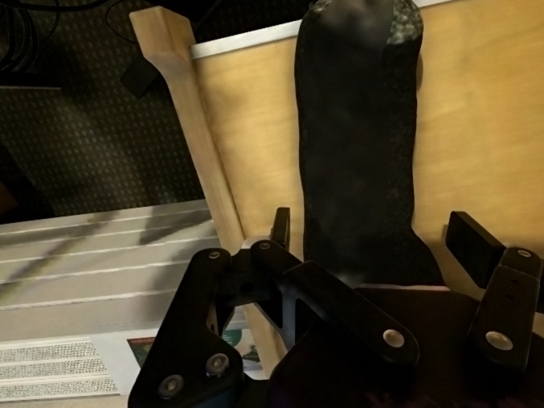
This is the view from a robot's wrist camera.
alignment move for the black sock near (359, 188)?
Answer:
Left: 1 mm; up: 11 mm
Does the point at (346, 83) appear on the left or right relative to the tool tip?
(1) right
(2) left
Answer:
(2)
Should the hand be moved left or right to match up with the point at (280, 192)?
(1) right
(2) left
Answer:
(2)
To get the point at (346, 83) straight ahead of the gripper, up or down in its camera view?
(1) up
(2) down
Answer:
(1)
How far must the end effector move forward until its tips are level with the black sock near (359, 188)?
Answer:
11 mm
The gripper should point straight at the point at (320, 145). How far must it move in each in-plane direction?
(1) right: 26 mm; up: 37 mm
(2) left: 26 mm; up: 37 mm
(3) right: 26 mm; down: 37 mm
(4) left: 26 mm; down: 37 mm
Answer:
(2)
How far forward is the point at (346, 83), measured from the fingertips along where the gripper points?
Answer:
14 mm
